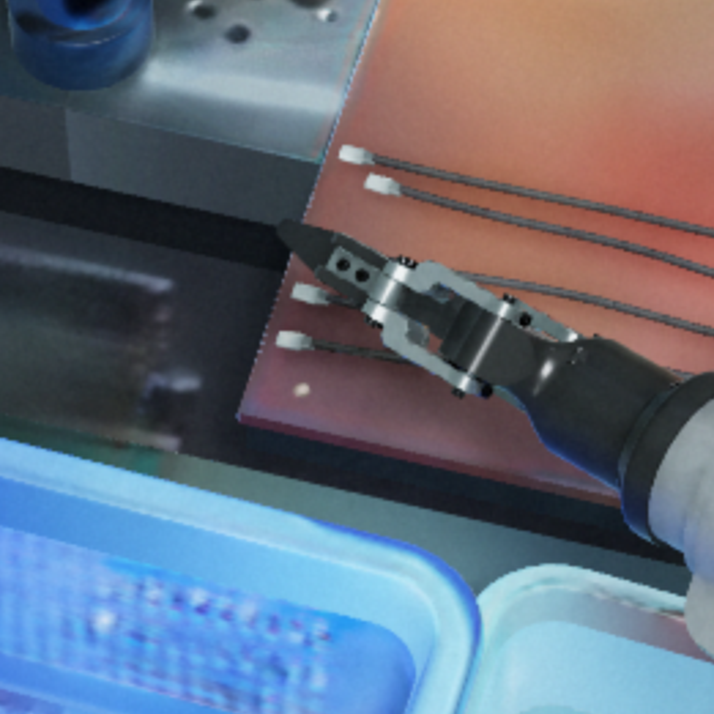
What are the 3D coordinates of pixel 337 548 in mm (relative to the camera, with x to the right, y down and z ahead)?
(-8, 81, 1561)

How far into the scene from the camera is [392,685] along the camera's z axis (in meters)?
1.589

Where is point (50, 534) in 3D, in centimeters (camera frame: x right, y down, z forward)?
(-13.2, 7.6, 159.7)

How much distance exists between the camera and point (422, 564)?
1.556 metres

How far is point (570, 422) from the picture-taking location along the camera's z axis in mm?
1381

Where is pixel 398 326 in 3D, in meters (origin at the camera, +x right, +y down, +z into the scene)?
(0.015, -0.011, 1.398)

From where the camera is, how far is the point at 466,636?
1.537 meters

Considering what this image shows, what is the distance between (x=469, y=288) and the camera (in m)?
1.389

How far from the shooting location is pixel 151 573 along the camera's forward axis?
159.6cm

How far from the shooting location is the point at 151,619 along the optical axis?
161.6 centimetres

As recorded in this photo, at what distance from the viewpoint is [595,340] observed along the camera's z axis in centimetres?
139.4

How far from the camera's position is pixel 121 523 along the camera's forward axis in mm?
1579

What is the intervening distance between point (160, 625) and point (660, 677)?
0.725 ft
